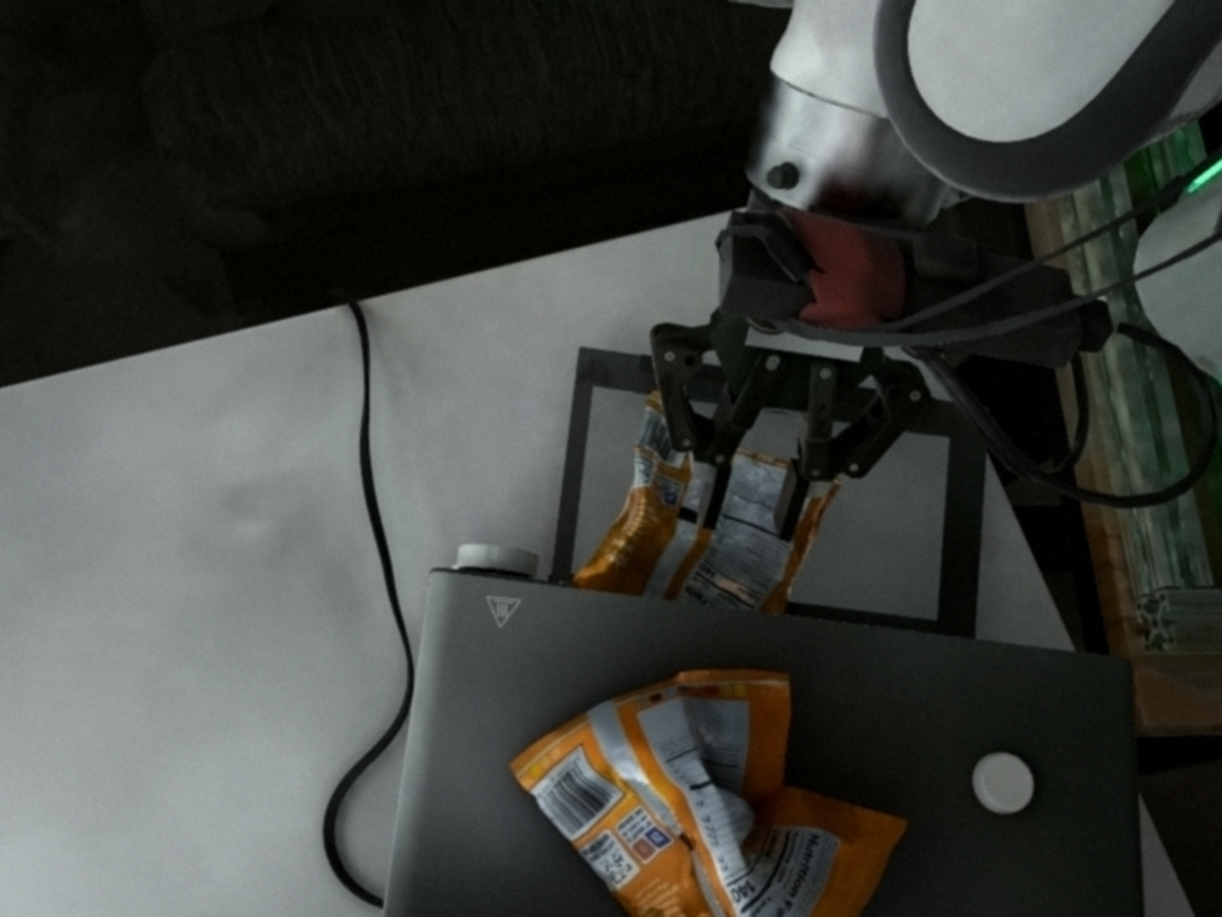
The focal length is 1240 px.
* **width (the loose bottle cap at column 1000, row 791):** 2.8 cm
